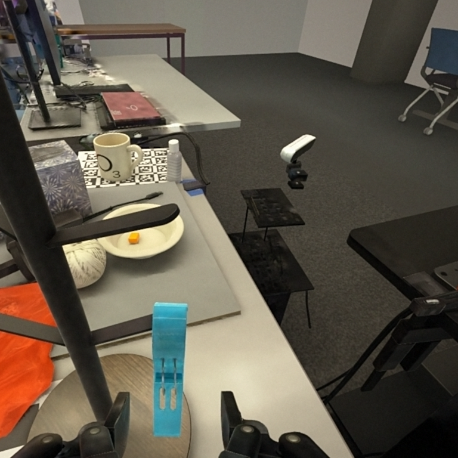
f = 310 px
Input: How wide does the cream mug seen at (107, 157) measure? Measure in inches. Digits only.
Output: 4.6
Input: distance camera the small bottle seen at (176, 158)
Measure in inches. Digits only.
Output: 28.5
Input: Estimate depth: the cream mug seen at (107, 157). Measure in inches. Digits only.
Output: 28.6
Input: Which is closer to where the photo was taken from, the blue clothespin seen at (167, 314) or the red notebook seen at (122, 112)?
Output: blue clothespin
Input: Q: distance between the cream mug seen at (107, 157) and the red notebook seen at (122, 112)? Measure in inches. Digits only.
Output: 16.3
